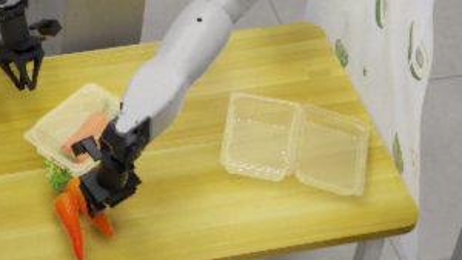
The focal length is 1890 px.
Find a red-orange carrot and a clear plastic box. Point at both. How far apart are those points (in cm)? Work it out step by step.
Red-orange carrot: at (68, 213), depth: about 358.9 cm
Clear plastic box: at (248, 142), depth: about 379.9 cm
Gap in the image plane: about 39.0 cm
Depth gap = 379.9 - 358.9 = 21.0 cm
Distance = sqrt(gap in the image plane^2 + depth gap^2) = sqrt(39.0^2 + 21.0^2) = 44.3 cm
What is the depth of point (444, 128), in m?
4.925
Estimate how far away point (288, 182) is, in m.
3.733
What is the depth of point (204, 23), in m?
3.494
